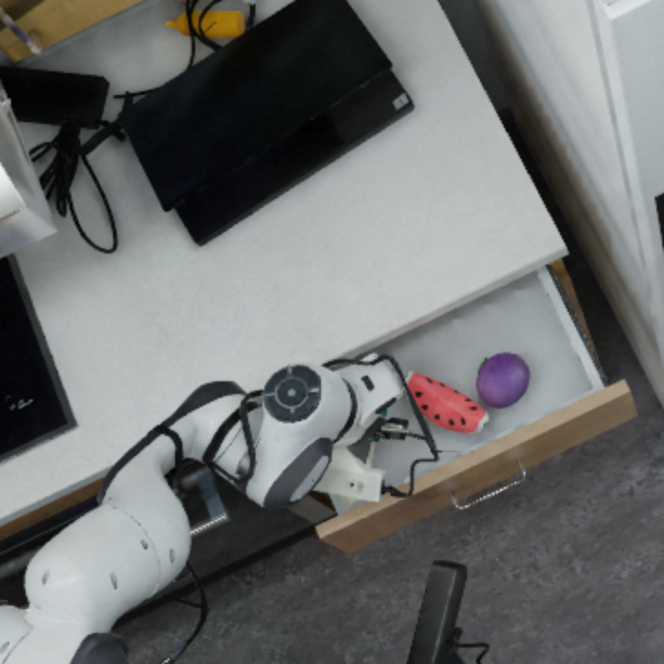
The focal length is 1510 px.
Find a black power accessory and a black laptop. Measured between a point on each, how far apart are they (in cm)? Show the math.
Black power accessory: at (42, 90), depth ≈ 214.0 cm
Black laptop: at (210, 124), depth ≈ 203.6 cm
Gap across the image ≈ 26.5 cm
Depth gap = 214.0 - 203.6 = 10.4 cm
Straight-line distance = √(gap across the image² + depth gap²) = √(26.5² + 10.4²) = 28.5 cm
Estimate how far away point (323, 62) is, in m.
2.027
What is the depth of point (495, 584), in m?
2.775
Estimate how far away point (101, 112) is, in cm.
213.8
